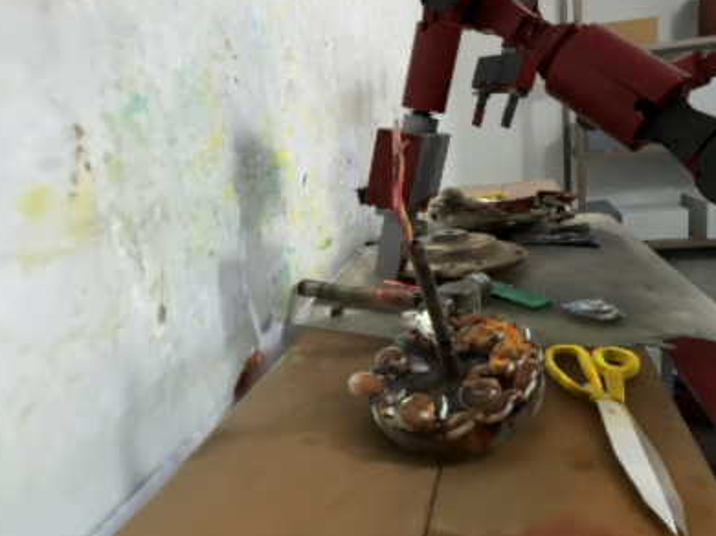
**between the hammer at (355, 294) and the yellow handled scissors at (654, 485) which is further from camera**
The hammer.

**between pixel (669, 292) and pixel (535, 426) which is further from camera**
Pixel (669, 292).

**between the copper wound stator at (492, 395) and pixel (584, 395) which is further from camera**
Pixel (584, 395).

